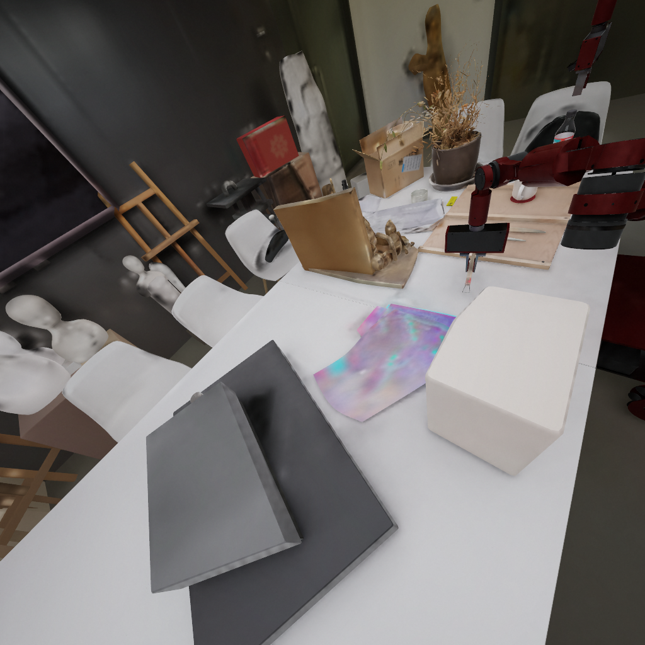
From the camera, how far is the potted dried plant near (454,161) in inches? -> 48.4 inches
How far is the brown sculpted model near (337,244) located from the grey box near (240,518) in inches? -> 35.7 inches
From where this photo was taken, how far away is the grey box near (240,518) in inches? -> 17.6 inches
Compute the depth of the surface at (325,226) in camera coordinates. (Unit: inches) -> 38.2 inches
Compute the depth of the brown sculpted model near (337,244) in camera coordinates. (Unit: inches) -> 40.0 inches
